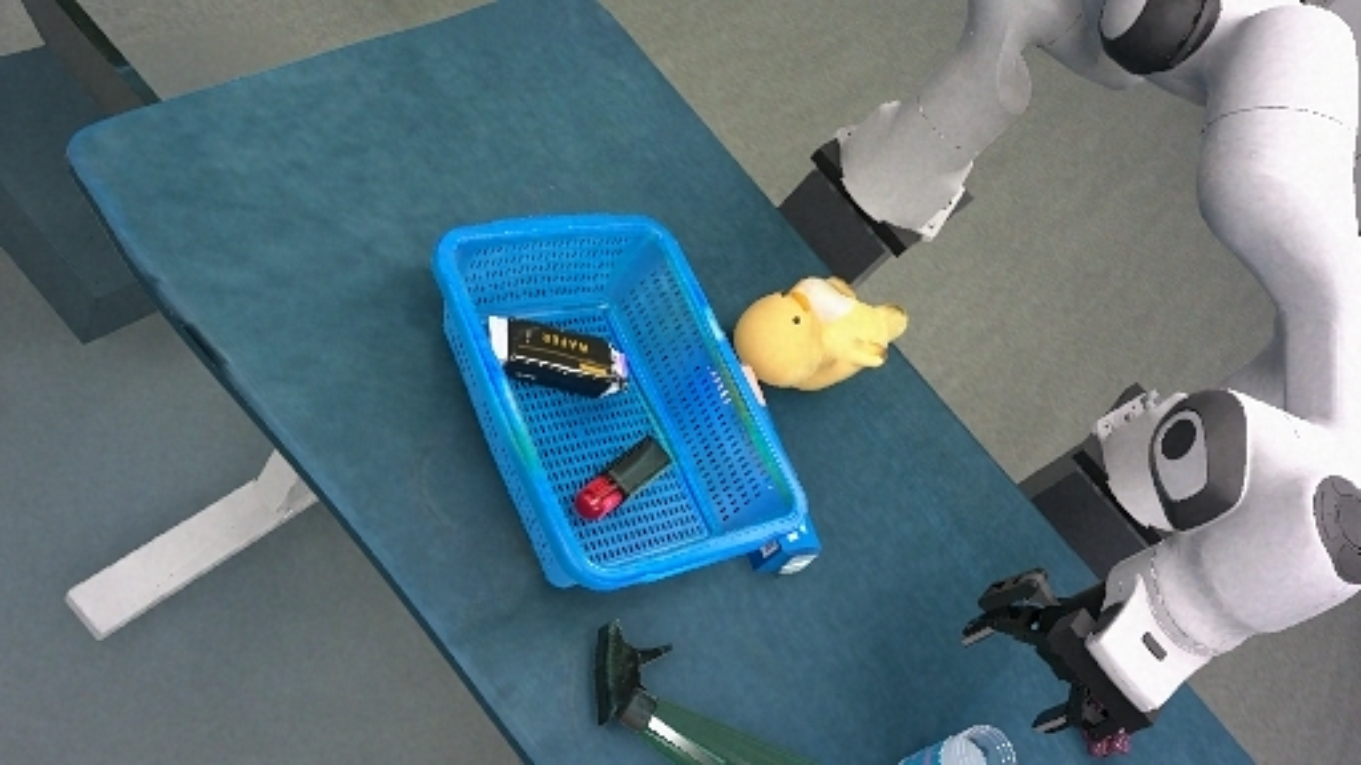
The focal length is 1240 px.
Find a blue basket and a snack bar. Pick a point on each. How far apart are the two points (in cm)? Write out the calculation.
Blue basket: at (455, 251), depth: about 106.6 cm
Snack bar: at (562, 367), depth: about 113.8 cm
Difference in the image plane: about 13.1 cm
Depth difference = 113.8 - 106.6 = 7.2 cm
Total distance = sqrt(difference in the image plane^2 + depth difference^2) = sqrt(13.1^2 + 7.2^2) = 14.9 cm
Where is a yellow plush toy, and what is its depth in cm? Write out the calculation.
Position in the image: (785, 354)
Edge pixels: (801, 281), (839, 381)
Apparent span = sqrt((839 - 801)^2 + (381 - 281)^2) = 107 px
Actual span: about 11.6 cm
Distance = focal length * actual span / apparent span = 1240 * 11.6 / 107 = 134.4 cm
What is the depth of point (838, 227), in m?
1.593
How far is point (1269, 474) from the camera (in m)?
0.841
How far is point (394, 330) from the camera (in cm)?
111.6
